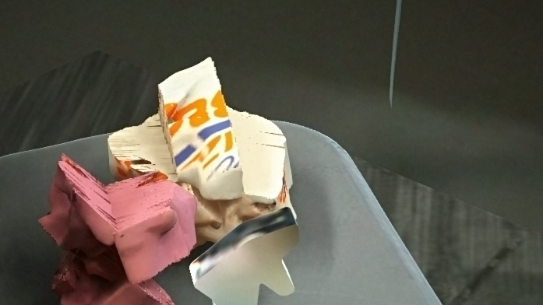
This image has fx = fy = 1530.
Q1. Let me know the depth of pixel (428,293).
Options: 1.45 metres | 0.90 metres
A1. 1.45 metres

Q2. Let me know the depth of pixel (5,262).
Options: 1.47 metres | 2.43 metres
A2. 1.47 metres

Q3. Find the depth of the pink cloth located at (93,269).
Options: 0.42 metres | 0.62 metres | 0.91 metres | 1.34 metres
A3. 1.34 metres

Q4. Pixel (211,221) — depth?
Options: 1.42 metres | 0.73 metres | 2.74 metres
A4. 1.42 metres

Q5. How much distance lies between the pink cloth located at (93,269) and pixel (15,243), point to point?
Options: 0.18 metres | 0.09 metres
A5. 0.18 metres

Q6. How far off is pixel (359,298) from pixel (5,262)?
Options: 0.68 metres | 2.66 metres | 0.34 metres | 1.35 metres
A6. 0.34 metres

